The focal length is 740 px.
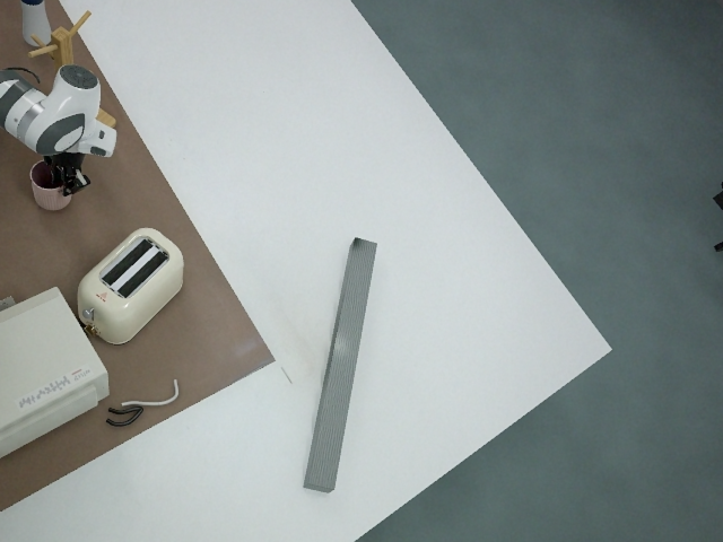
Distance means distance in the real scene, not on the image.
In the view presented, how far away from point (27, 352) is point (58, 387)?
8.9 cm

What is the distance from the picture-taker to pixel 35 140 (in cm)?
135.0

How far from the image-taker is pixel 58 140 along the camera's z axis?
136.4 centimetres

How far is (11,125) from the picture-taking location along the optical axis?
135.2 cm

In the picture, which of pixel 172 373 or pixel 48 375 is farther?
pixel 172 373

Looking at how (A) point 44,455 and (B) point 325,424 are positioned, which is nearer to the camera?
(A) point 44,455

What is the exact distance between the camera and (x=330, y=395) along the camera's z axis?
5.502ft

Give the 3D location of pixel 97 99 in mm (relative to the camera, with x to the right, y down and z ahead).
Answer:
(-506, -328, 1423)

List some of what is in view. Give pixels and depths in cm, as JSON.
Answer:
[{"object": "long grey bar", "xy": [325, 479], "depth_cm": 159.7}, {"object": "wooden mug rack", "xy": [61, 53], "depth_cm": 157.5}, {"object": "cream toaster", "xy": [151, 265], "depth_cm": 163.0}]

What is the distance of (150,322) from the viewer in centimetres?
168.3

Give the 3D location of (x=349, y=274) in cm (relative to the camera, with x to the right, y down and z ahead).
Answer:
(-2.9, 1.0, 181.9)

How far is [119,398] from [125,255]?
307mm

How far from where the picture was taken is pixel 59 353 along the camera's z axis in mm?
1405

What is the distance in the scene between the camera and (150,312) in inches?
64.37

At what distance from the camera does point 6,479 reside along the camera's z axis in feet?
4.827

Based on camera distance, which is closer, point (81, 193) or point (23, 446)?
point (23, 446)

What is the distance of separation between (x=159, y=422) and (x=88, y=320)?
268 mm

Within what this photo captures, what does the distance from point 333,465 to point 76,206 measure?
85.2cm
